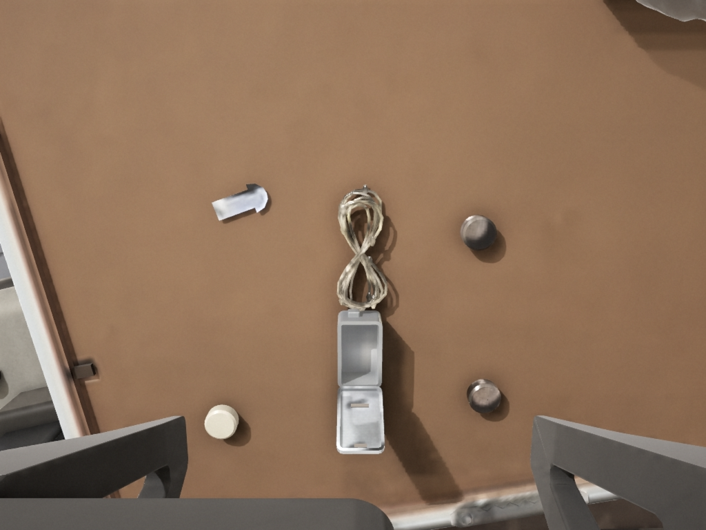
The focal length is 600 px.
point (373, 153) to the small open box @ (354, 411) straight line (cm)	9
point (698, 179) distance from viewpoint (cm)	20
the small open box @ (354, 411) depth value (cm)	20
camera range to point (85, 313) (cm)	21
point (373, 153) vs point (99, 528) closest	point (99, 528)
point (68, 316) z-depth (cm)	21
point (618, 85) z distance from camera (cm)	19
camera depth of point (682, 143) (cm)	20
